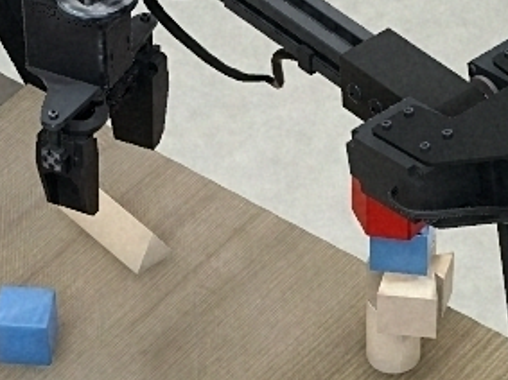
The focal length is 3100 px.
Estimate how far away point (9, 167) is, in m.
1.805
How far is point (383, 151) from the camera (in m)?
1.247
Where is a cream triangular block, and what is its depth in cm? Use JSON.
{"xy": [117, 237], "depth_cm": 174.9}
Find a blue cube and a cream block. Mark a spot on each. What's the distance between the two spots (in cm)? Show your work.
Blue cube: pixel (26, 339), depth ≈ 167.8 cm
Cream block: pixel (429, 296), depth ≈ 161.7 cm
Gap across the image ≈ 21.8 cm
Depth gap = 167.8 - 161.7 = 6.1 cm
Total distance = √(gap across the image² + depth gap²) = √(21.8² + 6.1²) = 22.6 cm
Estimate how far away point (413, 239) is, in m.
1.608
